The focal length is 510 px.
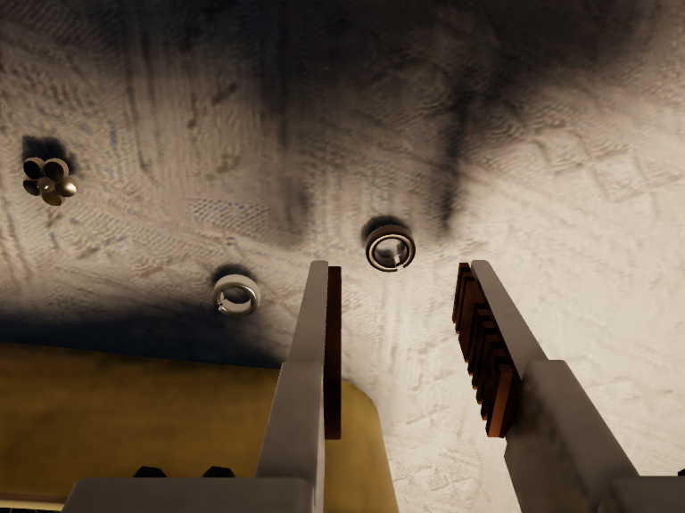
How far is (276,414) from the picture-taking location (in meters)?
0.07

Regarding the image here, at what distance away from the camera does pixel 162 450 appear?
128mm

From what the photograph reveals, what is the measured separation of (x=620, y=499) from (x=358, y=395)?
0.11 meters

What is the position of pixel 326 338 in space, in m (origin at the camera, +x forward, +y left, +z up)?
(0.095, 0.003, -0.015)

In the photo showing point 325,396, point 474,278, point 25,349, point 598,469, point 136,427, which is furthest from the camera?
point 25,349

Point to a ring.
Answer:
[382, 234]

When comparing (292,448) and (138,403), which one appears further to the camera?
(138,403)

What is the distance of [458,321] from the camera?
11.8cm

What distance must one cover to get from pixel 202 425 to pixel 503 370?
8.7cm

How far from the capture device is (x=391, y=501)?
140 mm

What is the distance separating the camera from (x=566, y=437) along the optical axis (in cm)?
7.0

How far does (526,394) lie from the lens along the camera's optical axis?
0.08m

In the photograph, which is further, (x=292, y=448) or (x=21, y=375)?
(x=21, y=375)

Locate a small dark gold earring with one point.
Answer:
(53, 173)

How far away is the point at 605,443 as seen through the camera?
68 millimetres

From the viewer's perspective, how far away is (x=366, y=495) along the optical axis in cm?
13.0

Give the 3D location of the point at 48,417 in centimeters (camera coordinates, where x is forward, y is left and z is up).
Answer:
(13.4, 7.7, -4.2)

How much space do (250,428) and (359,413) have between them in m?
0.04

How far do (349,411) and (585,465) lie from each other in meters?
0.10
